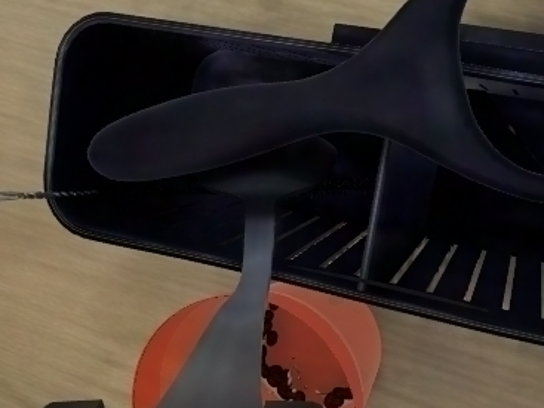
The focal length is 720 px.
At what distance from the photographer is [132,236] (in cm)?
20.0

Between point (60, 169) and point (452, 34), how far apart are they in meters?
0.115

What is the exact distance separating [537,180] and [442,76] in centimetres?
3.0

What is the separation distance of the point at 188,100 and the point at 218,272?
143 millimetres

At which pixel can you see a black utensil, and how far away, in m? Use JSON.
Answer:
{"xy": [230, 123], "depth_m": 0.174}

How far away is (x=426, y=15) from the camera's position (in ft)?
0.510

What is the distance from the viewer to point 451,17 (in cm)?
15.5

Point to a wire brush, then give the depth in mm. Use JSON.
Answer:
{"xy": [14, 195], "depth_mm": 198}

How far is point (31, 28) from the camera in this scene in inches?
13.16

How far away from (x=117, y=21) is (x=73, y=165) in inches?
1.79

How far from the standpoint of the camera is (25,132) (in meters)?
0.340

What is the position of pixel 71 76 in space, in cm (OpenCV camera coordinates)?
(-5.5, -3.5, 20.4)

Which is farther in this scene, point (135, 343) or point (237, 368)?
point (135, 343)

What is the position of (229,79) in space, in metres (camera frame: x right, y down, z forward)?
(-0.016, -0.046, 0.267)

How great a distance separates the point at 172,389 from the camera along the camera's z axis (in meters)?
0.101

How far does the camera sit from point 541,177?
0.489 ft

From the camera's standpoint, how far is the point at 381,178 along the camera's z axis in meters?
0.173
